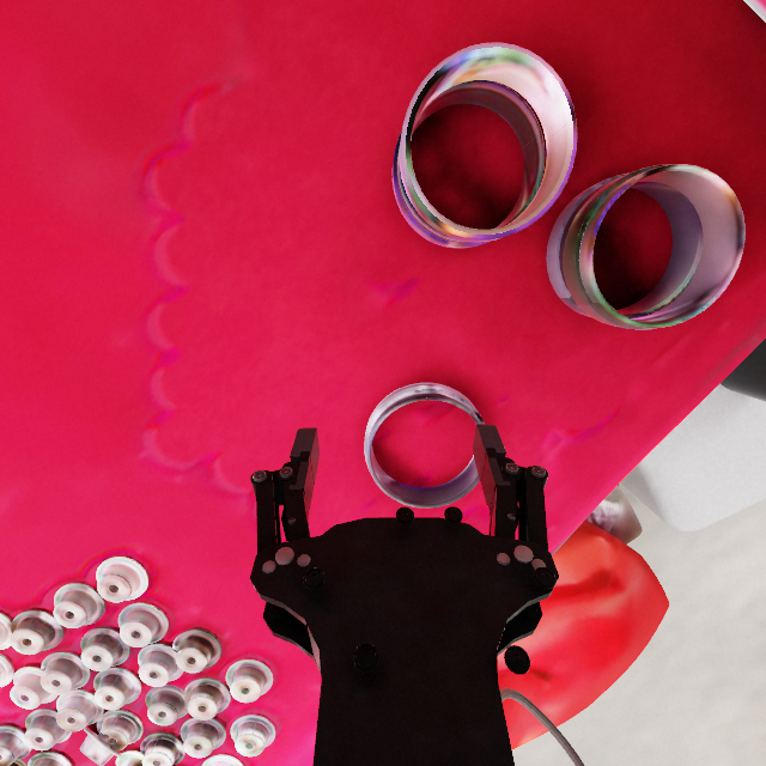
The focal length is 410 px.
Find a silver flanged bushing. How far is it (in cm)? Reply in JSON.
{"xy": [247, 728], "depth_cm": 30.0}
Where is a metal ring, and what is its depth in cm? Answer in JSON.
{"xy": [425, 393], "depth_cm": 22.8}
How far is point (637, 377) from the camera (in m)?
0.243
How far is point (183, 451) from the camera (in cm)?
25.2
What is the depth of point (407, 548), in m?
0.126
